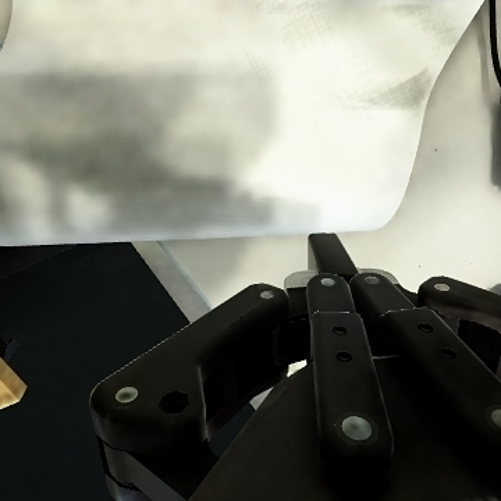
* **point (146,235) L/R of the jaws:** Left.
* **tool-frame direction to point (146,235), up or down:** Down.
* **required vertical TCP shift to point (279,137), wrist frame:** Up: 2 cm.
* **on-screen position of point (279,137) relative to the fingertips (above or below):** Above.
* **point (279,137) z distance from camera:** 30 cm.
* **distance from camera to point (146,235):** 31 cm.
